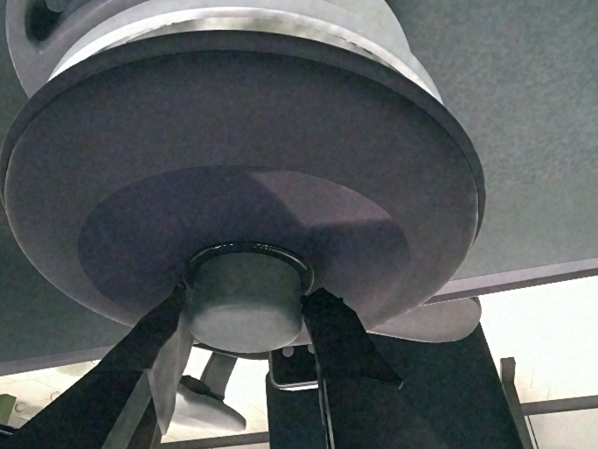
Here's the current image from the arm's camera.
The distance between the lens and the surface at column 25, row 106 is 9 centimetres.
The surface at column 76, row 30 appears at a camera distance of 10 centimetres.
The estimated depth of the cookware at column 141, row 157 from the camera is 8 centimetres.
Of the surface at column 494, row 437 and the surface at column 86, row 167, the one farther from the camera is the surface at column 494, row 437.
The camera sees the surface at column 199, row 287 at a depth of 10 centimetres.
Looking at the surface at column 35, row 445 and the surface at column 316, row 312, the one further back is the surface at column 316, row 312.
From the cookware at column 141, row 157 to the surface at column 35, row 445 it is 5 centimetres.
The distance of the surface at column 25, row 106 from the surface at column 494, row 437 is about 61 centimetres.
